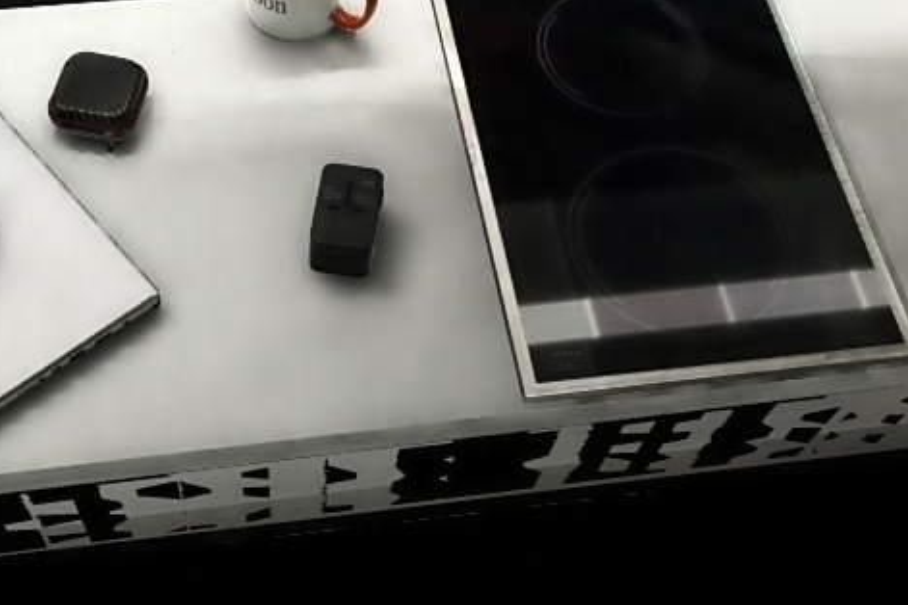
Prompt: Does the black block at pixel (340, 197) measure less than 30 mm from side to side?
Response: No.

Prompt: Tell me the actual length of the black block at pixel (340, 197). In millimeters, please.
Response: 86

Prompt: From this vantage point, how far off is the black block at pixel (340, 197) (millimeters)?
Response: 920

